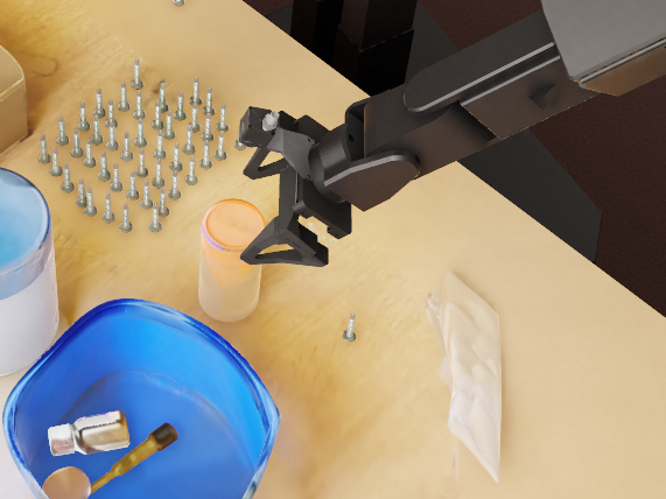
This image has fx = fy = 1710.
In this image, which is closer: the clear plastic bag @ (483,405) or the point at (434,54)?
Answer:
the clear plastic bag @ (483,405)
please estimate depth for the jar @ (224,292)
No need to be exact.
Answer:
roughly 5 feet
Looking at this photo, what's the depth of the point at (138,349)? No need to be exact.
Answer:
roughly 5 feet
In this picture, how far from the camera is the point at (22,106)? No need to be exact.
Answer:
roughly 6 feet
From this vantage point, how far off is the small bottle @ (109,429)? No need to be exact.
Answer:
roughly 5 feet
